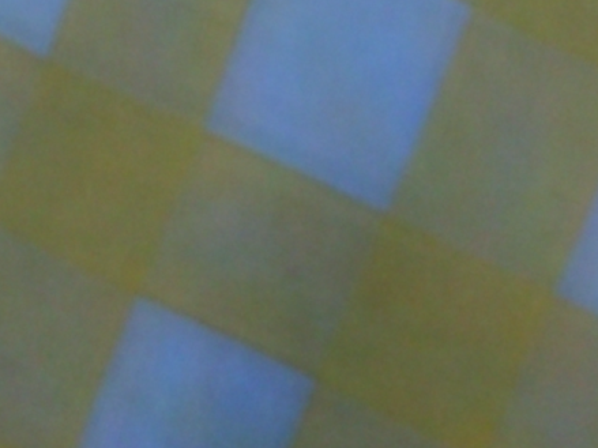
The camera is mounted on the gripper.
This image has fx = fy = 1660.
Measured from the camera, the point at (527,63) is 21.7 cm away.
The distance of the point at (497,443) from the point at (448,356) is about 1.4 cm.
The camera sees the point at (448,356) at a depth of 22.5 cm.
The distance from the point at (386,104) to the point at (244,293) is 3.4 cm.
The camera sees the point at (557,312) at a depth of 22.0 cm.
